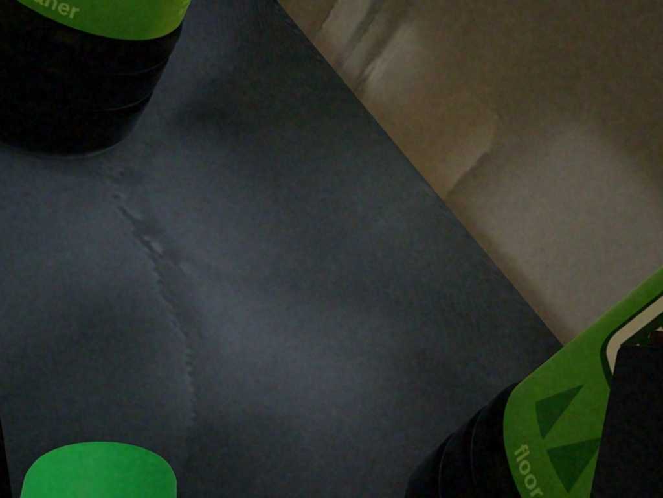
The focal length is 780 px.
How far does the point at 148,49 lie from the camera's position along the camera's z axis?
226 millimetres

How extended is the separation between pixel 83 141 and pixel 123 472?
12.9 cm

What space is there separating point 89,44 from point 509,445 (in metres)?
0.151

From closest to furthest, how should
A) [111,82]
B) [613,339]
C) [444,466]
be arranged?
[613,339]
[444,466]
[111,82]

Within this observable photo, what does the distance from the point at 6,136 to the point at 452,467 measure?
158 millimetres

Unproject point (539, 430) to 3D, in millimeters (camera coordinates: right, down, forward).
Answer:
(48, 41, 179)

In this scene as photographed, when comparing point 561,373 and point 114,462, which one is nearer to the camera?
point 114,462

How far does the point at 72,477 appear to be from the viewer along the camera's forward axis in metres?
0.137

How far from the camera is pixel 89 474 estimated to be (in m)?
0.138

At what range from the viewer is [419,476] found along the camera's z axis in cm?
21.6

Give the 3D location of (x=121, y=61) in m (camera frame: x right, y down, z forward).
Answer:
(-0.059, -0.053, 0.221)

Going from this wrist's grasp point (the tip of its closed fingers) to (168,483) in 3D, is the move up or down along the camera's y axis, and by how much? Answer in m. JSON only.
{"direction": "down", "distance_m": 0.026}

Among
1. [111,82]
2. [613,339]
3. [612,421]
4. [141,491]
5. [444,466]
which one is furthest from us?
[111,82]

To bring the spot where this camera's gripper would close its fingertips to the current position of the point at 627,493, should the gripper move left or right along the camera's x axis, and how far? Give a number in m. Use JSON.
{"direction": "right", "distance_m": 0.025}

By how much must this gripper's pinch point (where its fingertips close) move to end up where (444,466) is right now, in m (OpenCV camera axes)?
(0.032, 0.039, 0.140)

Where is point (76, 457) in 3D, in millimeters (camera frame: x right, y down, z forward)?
(-46, 37, 140)

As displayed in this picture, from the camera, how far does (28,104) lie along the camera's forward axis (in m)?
0.223

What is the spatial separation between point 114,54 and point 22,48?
0.024m

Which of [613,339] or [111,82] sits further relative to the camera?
[111,82]

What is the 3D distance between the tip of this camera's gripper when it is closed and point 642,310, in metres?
0.121

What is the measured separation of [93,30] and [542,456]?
6.20 inches

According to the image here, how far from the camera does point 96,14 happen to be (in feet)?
0.681

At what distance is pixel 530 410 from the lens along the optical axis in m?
0.185

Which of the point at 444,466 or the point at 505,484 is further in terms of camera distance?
the point at 444,466

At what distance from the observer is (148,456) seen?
145 mm

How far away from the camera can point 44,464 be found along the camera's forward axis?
5.57 inches
